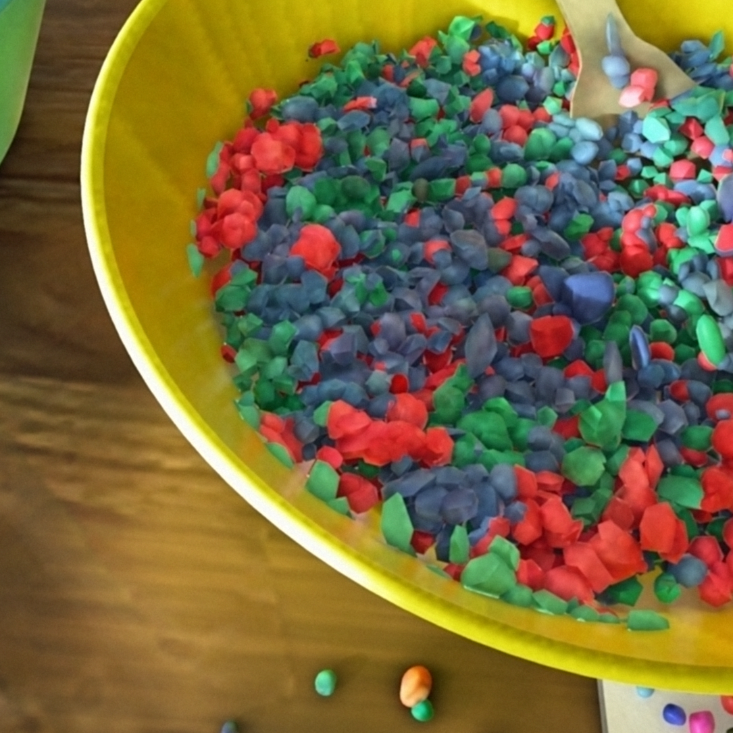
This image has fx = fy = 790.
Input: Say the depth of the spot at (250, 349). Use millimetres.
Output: 137mm
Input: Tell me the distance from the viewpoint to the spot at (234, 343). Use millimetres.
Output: 142mm
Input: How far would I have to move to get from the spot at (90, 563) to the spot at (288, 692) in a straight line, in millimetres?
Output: 46mm
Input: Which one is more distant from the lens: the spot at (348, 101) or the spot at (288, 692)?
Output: The spot at (348, 101)
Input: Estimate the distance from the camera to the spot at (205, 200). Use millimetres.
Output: 154mm
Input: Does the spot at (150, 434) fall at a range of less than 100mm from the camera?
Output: No
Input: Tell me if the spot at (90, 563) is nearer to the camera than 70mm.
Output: No
